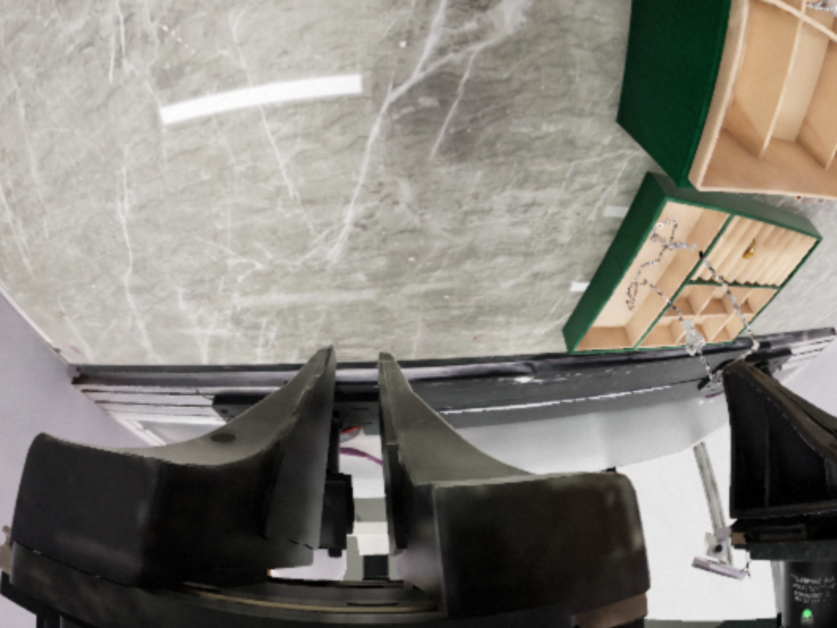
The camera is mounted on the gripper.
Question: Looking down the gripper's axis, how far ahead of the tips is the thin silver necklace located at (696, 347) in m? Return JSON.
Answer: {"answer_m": 0.009}

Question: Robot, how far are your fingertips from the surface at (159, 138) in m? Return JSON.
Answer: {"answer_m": 0.141}

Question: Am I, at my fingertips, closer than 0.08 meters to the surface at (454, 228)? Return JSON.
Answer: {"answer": false}

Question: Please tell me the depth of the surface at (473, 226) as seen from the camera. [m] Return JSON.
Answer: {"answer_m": 0.211}

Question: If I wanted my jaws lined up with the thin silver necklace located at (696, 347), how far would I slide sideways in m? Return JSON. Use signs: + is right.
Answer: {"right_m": 0.187}

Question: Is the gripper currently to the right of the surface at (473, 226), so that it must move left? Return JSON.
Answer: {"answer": false}

